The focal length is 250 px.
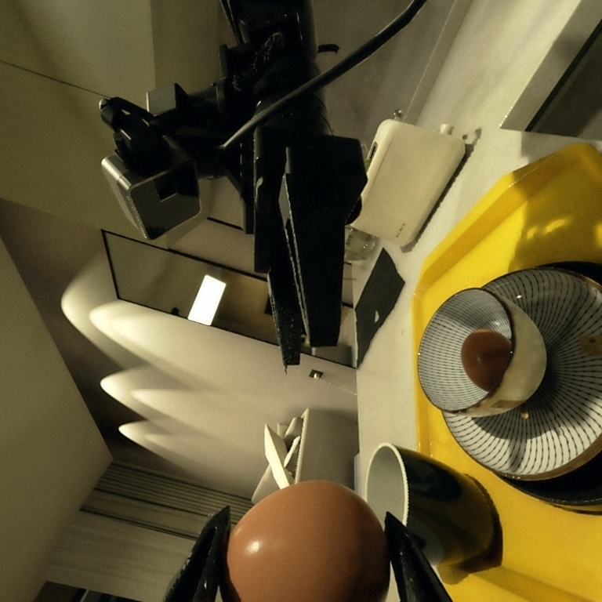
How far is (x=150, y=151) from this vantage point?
12.7 centimetres

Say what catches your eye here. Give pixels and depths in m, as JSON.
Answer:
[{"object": "striped bowl", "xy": [444, 394], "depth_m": 0.253}, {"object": "black cloth", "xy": [380, 300], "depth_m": 0.694}, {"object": "toaster", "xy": [397, 164], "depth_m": 0.494}]

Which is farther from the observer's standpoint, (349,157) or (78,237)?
(78,237)

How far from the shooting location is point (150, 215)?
0.143 metres

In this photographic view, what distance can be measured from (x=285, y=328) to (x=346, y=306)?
4.259 ft

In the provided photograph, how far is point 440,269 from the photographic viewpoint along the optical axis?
428 millimetres

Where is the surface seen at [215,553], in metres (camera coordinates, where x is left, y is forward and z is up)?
(0.029, 0.086, -0.086)

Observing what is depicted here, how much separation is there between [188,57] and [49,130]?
45.6cm

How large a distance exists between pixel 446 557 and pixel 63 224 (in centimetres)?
194.3

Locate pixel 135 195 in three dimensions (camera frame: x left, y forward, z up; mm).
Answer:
(83, 128, 53)

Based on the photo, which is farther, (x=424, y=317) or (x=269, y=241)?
(x=424, y=317)

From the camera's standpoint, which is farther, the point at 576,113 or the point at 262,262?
the point at 576,113

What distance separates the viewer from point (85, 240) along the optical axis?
1.422m

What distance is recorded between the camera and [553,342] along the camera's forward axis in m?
0.214

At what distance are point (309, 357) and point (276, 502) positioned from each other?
1.692 metres

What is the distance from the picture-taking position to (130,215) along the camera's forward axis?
0.146 metres

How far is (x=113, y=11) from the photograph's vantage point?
567mm

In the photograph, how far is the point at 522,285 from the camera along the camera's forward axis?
24.6 cm
